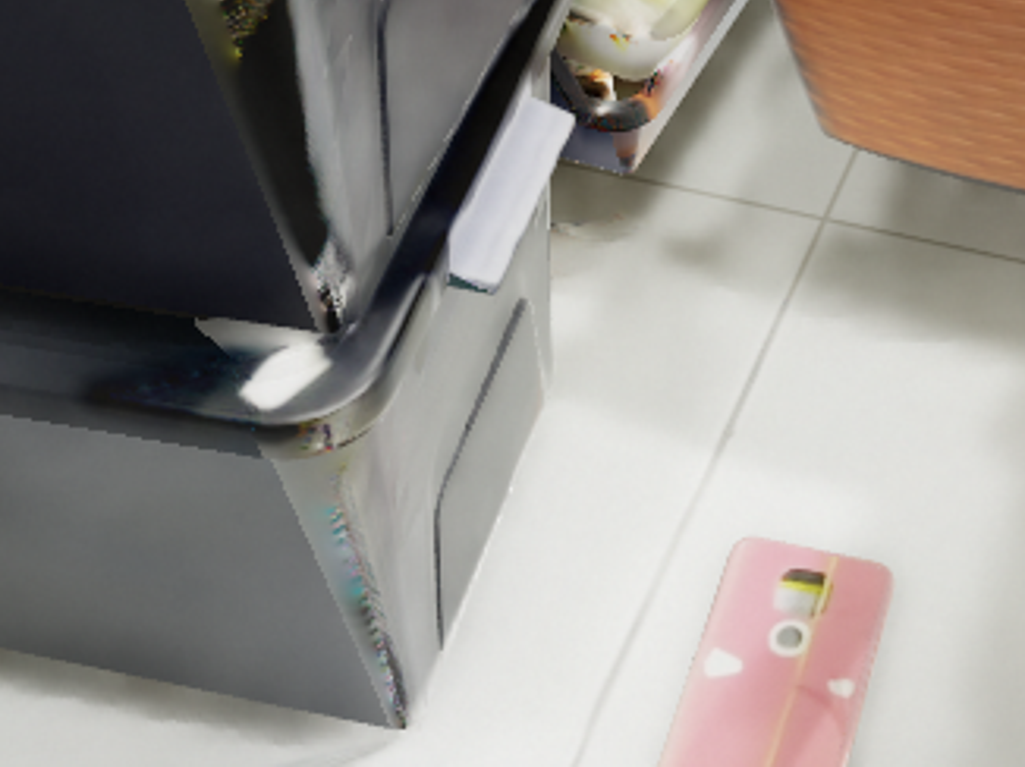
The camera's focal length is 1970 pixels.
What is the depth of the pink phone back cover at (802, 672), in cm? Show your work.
Actual size ≈ 7.8 cm
Edges: (698, 645), (867, 690)
Size in the image = sqrt((867 - 698)^2 + (690 - 645)^2) = 175 px
Distance from the camera = focal length * actual size / size in the image = 1970 * 7.8 / 175 = 87.8 cm
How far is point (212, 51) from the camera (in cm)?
56.9
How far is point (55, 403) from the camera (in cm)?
68.9
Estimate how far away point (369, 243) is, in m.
0.68
